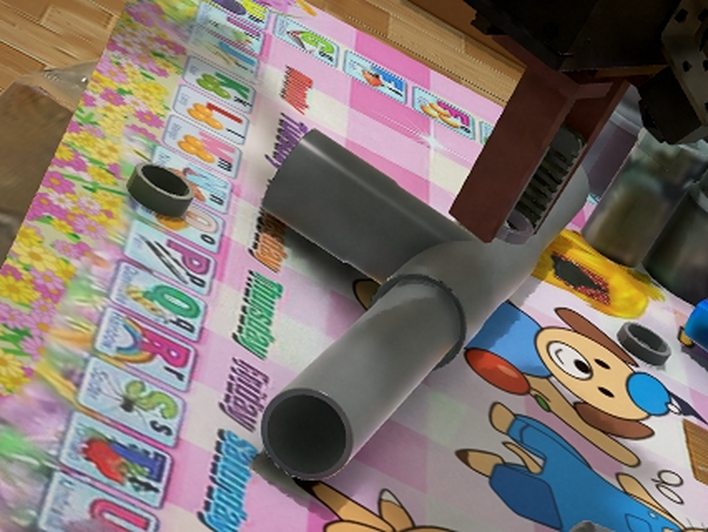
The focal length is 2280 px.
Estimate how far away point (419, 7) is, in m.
2.476
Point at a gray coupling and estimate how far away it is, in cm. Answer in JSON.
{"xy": [617, 238], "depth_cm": 105.1}
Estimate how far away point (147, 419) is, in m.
0.707
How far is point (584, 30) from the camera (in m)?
0.728
